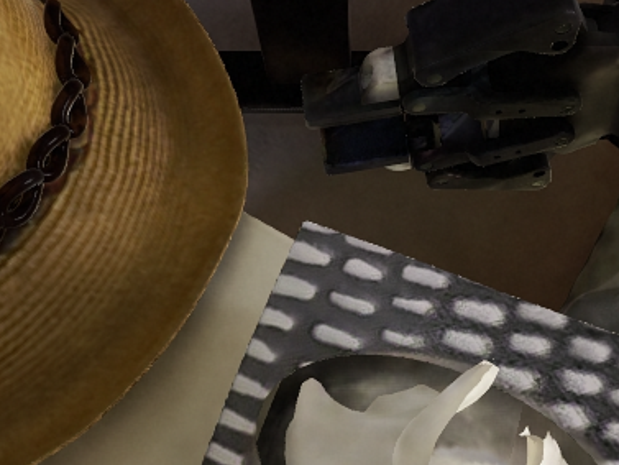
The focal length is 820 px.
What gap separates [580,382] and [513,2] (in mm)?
135

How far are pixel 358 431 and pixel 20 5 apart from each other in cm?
22.3

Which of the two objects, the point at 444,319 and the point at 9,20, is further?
the point at 9,20

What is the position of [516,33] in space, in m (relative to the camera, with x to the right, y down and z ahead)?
(0.069, -0.066, 0.273)

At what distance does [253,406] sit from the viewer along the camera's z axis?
20.9cm

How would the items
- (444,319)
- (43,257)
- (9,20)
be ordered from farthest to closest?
(43,257) → (9,20) → (444,319)

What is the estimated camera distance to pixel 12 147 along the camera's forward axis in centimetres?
31.1

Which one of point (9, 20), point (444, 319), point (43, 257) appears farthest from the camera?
point (43, 257)

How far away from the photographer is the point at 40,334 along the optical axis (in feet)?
1.08

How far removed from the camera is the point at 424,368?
0.730 ft

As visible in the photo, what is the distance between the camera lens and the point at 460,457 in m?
0.21

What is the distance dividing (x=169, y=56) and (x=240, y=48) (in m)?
0.80

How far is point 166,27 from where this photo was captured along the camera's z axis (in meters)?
0.40

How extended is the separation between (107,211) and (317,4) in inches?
21.46

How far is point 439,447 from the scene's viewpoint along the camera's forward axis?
210 millimetres

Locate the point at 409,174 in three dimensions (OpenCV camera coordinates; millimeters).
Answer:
(135, -77, 1101)

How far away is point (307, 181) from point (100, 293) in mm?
774

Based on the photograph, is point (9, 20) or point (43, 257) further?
point (43, 257)

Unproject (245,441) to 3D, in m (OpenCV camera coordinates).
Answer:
(-0.016, 0.053, 0.207)

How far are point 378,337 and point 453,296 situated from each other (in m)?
0.02

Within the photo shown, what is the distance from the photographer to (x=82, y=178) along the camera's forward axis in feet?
1.14

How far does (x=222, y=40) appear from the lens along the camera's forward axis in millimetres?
1186
